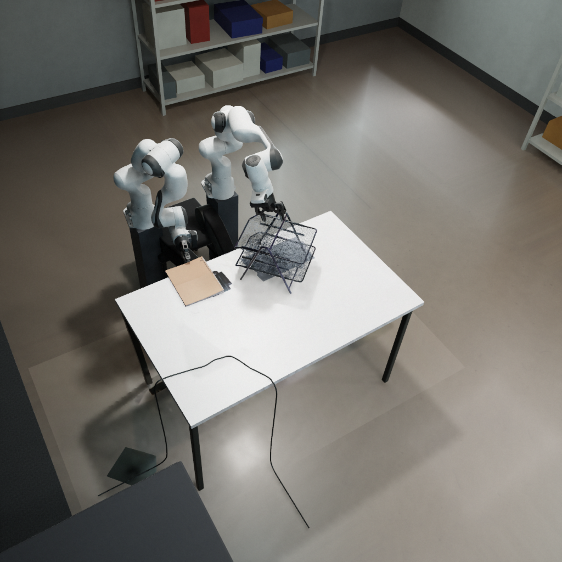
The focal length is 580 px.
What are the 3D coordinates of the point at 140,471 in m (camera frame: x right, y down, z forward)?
(-0.719, 0.972, 2.971)

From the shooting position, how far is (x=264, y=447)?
3098 millimetres

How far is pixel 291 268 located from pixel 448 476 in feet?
4.50

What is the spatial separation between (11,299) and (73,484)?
1.36 metres

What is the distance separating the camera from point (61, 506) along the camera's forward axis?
282.5 cm

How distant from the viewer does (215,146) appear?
3138mm

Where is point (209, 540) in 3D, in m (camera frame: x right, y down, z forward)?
(-0.260, 0.943, 2.114)

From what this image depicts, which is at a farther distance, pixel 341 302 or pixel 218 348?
pixel 341 302

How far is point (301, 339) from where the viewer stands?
266.7 cm

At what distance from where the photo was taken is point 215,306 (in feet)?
9.09

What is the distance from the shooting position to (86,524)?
83.68 inches

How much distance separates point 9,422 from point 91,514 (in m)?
1.21

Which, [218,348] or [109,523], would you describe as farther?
[218,348]

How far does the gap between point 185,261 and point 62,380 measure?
105.0 centimetres

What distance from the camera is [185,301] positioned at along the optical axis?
2769 mm

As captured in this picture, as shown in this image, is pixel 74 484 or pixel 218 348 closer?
pixel 218 348

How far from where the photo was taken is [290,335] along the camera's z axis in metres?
2.68

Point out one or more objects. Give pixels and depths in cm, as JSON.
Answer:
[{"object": "spiral notebook", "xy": [186, 283], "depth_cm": 284.4}, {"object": "black mesh file tray", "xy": [253, 259], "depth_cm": 275.5}]
